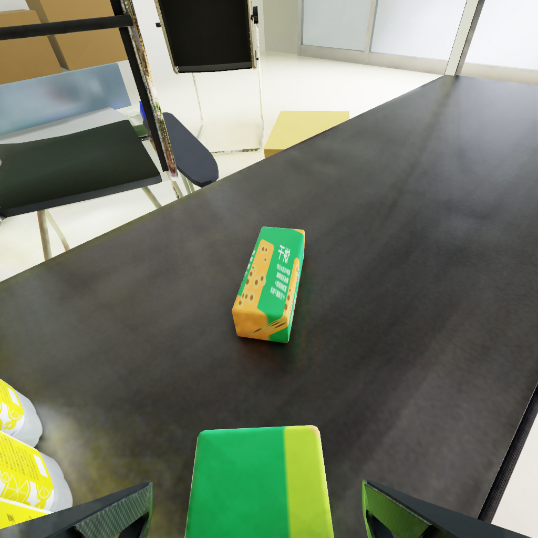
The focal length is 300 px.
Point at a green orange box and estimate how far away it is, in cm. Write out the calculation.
Position in the image: (270, 263)
Endpoints: (243, 278), (298, 287)
Span in pixels = √((298 − 243)² + (287 − 278)²) = 56 px
Physical span ≈ 6.0 cm
Depth = focal length × physical span ÷ span in pixels = 300 × 6.0 ÷ 56 = 32.1 cm
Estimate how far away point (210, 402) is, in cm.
25.7
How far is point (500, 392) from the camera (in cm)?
25.1
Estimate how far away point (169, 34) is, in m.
1.530
